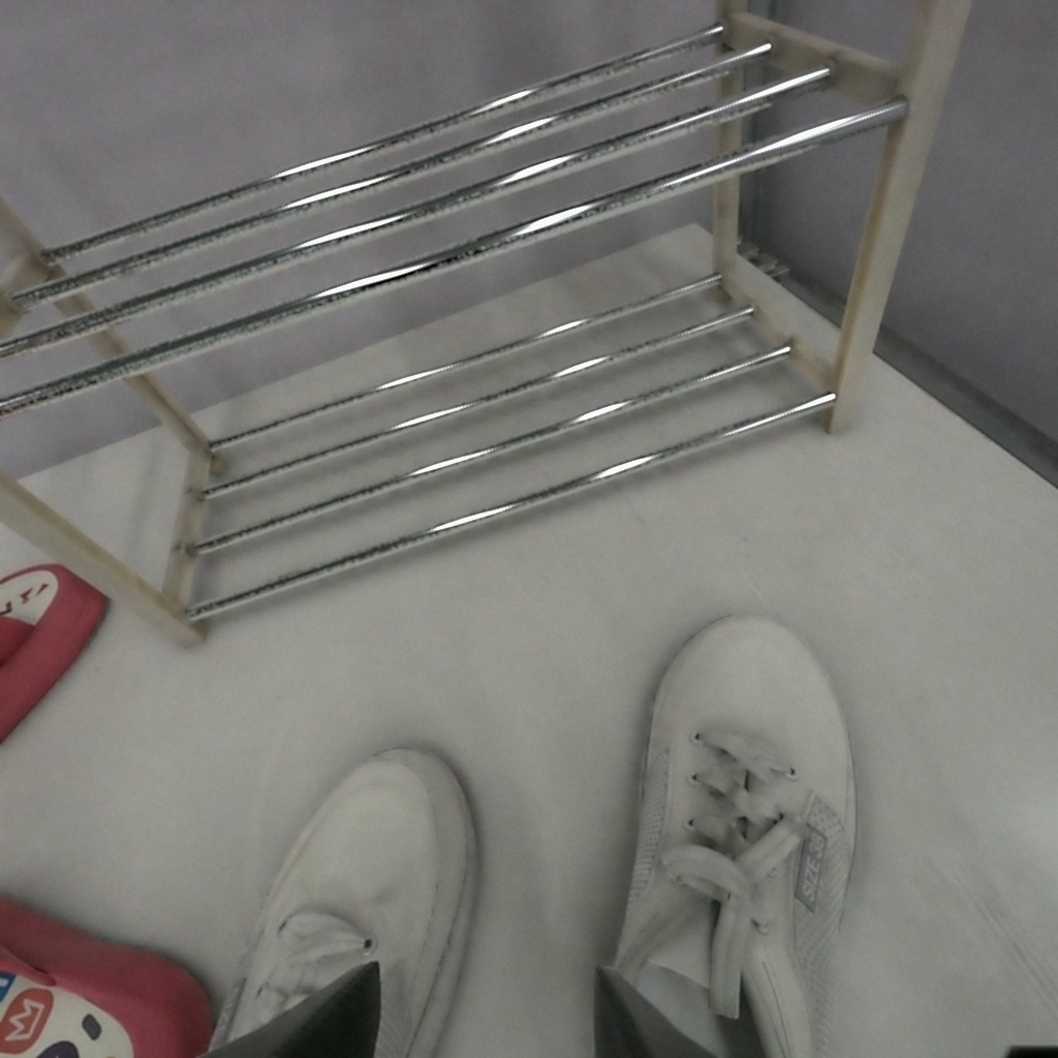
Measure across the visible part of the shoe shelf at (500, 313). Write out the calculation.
Real size ≈ 24.8 cm
Edge pixels: (445, 113), (551, 499)
Size in the image = √((551 - 445)² + (499 - 113)²) = 400 px
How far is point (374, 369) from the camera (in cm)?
55.7
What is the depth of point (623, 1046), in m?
0.075
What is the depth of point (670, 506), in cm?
38.3
